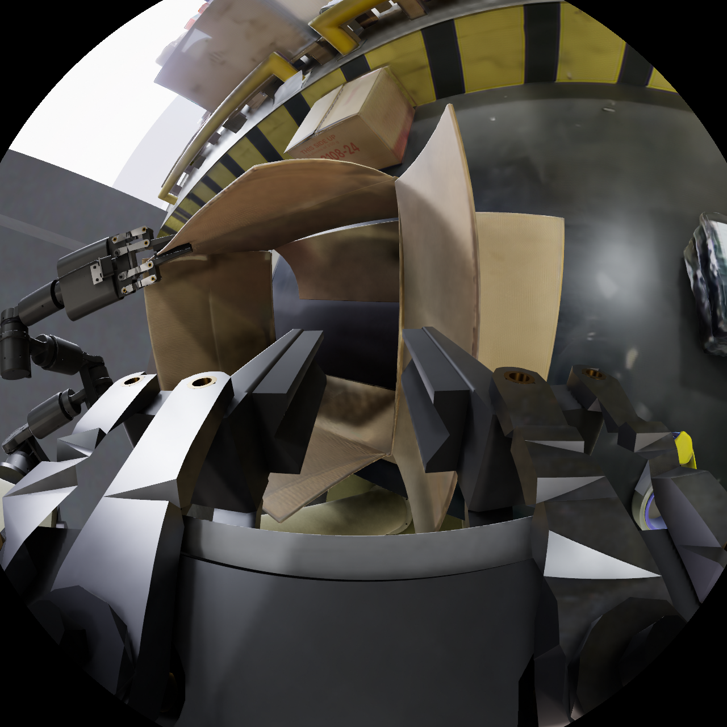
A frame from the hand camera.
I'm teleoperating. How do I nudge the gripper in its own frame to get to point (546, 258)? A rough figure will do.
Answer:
23 centimeters right, then 6 centimeters up, then 22 centimeters forward
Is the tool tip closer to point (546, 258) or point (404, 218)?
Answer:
point (404, 218)
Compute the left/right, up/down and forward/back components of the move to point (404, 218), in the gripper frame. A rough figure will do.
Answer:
3 centimeters right, then 8 centimeters up, then 15 centimeters forward
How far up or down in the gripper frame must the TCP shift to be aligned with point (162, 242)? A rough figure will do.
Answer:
9 centimeters up
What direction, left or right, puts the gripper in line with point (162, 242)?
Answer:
left
